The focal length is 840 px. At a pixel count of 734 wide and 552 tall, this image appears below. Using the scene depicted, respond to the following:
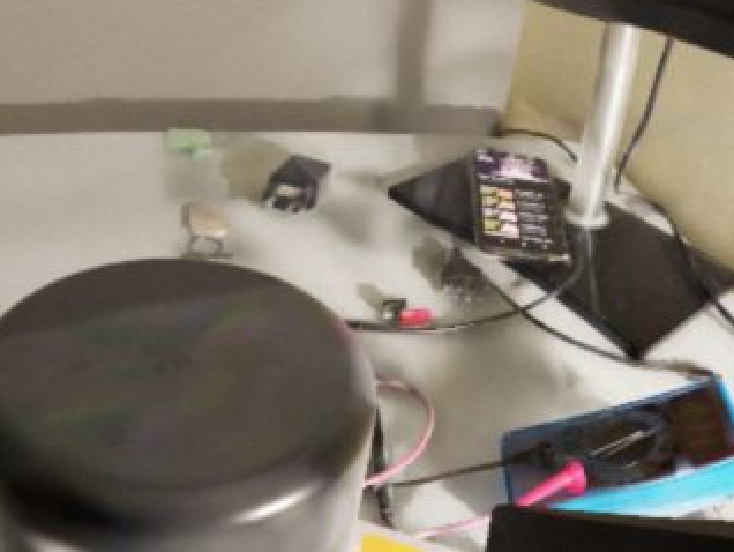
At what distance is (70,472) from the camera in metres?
0.082

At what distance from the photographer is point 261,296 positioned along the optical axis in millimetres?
114

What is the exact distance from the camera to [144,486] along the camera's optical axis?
0.082 metres

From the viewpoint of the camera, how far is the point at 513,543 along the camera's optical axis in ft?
0.313

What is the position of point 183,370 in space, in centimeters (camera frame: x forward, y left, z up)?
(9.9, 2.2, -1.1)

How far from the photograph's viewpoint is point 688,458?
383 millimetres

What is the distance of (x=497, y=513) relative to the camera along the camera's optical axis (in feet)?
0.332

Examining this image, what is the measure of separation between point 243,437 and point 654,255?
63.3 cm

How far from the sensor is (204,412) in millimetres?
93

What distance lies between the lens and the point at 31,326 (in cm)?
10.2

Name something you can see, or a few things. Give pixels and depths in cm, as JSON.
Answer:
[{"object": "black smartphone", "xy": [536, 232], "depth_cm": 65.1}, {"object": "black charger", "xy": [289, 195], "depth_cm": 65.2}]

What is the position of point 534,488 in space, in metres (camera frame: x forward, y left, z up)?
(0.403, -0.085, -0.103)
